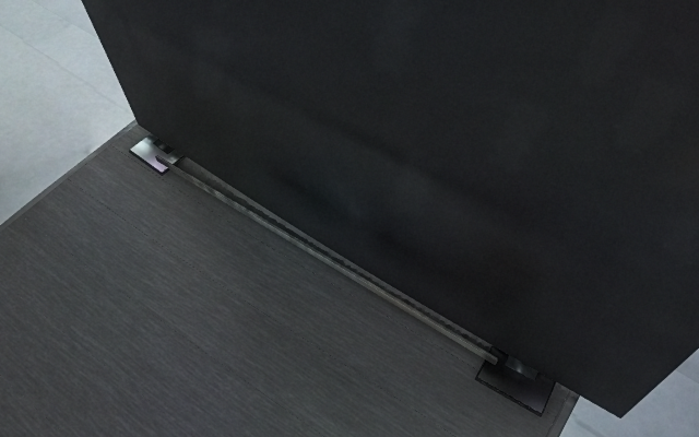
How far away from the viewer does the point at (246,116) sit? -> The point at (246,116) has a depth from the camera of 64.2 centimetres.
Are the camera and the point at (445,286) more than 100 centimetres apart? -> no
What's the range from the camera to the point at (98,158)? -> The distance between the camera and the point at (98,158) comes out to 86.1 centimetres.
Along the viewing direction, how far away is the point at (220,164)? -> In this image, the depth of the point at (220,164) is roughly 78.3 centimetres.
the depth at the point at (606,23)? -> The range from the camera to the point at (606,23) is 32.1 centimetres.
